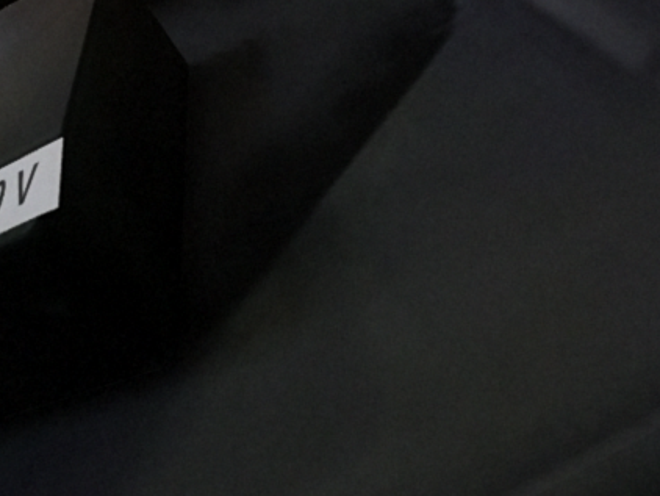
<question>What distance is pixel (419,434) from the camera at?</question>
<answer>I'd say 154 millimetres.</answer>
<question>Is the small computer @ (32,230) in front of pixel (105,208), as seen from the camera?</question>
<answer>Yes</answer>
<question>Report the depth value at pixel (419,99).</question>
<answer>Maybe 215 millimetres.</answer>
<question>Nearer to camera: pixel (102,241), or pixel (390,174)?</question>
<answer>That's pixel (102,241).</answer>
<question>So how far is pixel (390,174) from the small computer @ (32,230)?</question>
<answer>Looks like 103 millimetres.</answer>
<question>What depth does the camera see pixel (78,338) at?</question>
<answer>I'd say 171 millimetres.</answer>
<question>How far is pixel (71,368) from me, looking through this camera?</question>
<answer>Roughly 181 millimetres.</answer>
